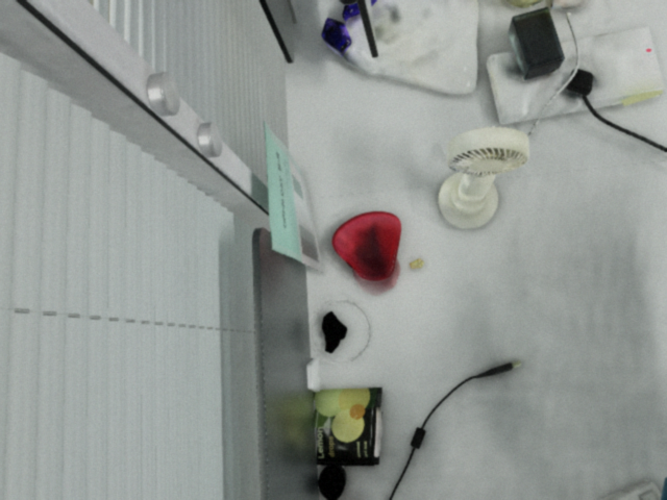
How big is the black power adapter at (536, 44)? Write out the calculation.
Physical size: about 8.9 cm
Edge pixels: (525, 12), (546, 74)
Size in pixels = sqrt((546 - 525)^2 + (74 - 12)^2) = 65 px
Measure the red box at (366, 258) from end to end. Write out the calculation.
Physical size: about 11.4 cm
Edge pixels: (366, 212), (366, 292)
Size in pixels = 292 - 212 = 80 px
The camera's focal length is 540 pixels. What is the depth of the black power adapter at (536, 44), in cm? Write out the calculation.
Distance = focal length * physical size / size in pixels = 540 * 8.9 / 65 = 73.9 cm
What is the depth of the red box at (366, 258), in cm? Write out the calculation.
Distance = focal length * physical size / size in pixels = 540 * 11.4 / 80 = 77.0 cm
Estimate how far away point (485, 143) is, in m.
0.574
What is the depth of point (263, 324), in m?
0.538
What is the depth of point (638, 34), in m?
0.757
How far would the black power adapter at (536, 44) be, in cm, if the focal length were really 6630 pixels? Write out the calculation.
Distance = focal length * physical size / size in pixels = 6630 * 8.9 / 65 = 907.8 cm
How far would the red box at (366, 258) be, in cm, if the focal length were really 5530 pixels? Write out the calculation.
Distance = focal length * physical size / size in pixels = 5530 * 11.4 / 80 = 788.0 cm
